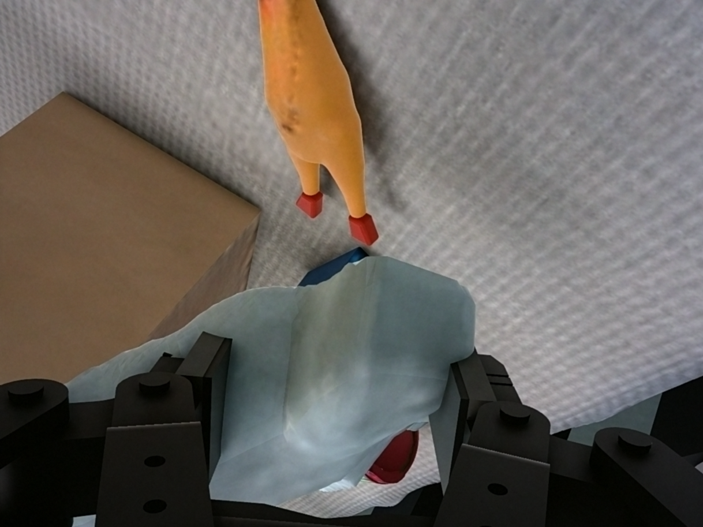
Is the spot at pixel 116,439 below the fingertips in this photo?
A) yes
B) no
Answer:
A
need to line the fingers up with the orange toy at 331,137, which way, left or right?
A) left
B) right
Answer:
A
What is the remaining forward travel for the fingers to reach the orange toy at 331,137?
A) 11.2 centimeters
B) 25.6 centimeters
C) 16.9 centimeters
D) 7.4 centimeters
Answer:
C
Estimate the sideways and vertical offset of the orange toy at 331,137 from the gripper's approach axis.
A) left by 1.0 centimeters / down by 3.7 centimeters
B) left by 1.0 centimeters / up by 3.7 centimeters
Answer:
B
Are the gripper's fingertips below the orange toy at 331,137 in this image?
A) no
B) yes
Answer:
B
